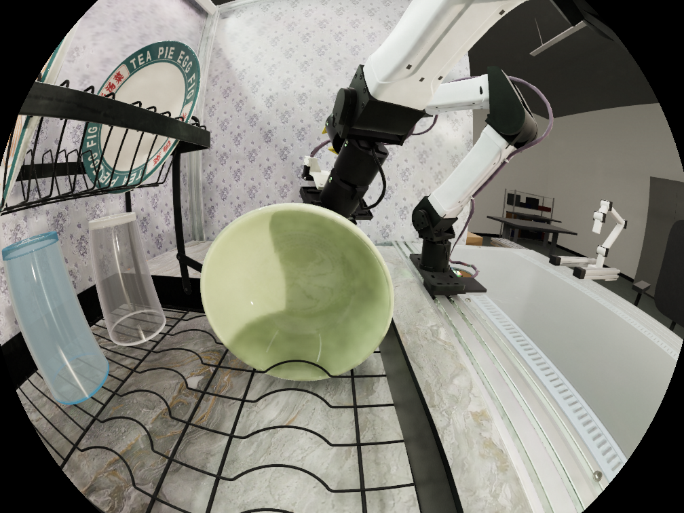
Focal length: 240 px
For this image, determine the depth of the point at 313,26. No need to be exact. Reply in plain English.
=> About 0.59m from the camera.
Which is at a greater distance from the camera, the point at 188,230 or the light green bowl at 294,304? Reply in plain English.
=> The point at 188,230, I'd say.
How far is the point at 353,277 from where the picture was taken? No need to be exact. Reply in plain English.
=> 0.23m or so.
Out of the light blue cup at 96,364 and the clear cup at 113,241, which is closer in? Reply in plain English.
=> It looks like the light blue cup is nearer.
